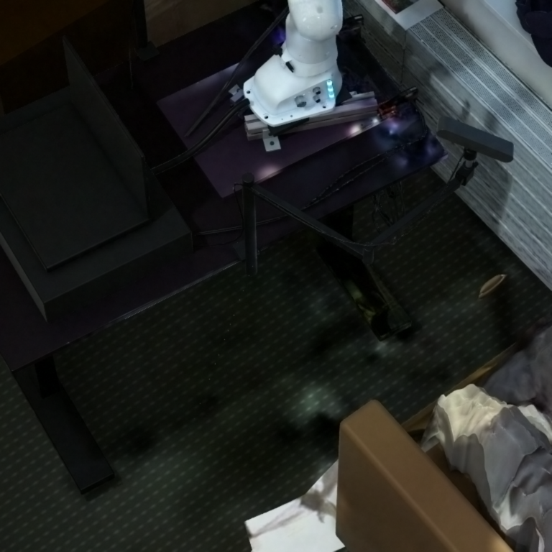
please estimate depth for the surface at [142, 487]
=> 4.87 metres
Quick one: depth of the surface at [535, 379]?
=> 4.38 metres
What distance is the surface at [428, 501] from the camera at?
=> 4.09 metres
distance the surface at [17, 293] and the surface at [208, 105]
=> 0.63 metres
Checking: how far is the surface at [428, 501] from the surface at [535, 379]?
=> 0.45 metres
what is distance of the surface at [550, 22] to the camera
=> 4.52 metres
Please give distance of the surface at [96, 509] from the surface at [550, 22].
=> 1.59 metres
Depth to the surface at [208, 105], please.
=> 4.52 metres
